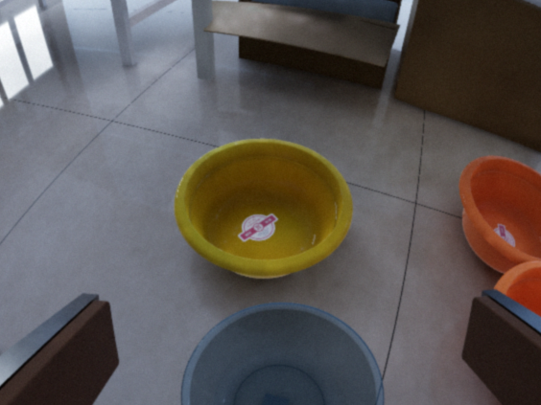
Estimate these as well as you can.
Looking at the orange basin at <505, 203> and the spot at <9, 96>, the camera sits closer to the orange basin at <505, 203>.
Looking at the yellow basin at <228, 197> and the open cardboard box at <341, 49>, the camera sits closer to the yellow basin.
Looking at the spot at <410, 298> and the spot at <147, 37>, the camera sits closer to the spot at <410, 298>.
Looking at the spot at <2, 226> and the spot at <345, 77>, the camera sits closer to the spot at <2, 226>.
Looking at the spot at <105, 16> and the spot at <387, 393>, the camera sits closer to the spot at <387, 393>.
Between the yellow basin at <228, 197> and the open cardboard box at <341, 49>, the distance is 480 mm.
